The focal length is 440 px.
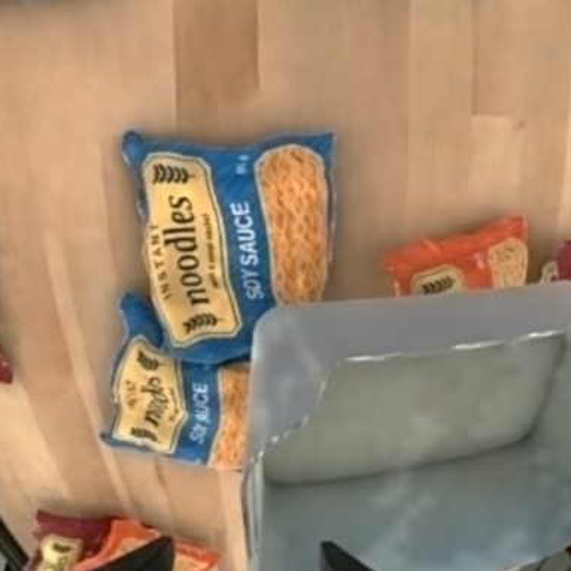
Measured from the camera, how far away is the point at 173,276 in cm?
23.4

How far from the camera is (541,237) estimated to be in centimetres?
30.7

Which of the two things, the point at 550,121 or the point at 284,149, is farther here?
the point at 550,121

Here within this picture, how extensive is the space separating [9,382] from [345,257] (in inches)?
10.02

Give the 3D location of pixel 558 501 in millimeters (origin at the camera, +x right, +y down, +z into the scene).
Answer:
(162, 134, 209)

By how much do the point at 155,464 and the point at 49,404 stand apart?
0.100 meters

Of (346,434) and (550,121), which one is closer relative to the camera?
(346,434)

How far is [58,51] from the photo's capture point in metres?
0.201

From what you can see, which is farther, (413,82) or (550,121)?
(550,121)

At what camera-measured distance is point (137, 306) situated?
0.838 feet

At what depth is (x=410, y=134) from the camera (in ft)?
0.841

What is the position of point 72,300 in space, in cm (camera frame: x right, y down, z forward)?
(-14.0, 1.2, 26.7)

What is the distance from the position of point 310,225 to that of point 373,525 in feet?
0.552

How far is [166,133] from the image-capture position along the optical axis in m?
0.233

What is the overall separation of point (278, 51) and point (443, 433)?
0.782 feet

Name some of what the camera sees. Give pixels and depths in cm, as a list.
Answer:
- light grey plastic bin (464,445): 24.5 cm

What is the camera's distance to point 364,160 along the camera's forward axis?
259 mm

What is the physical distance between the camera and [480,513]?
0.214 m
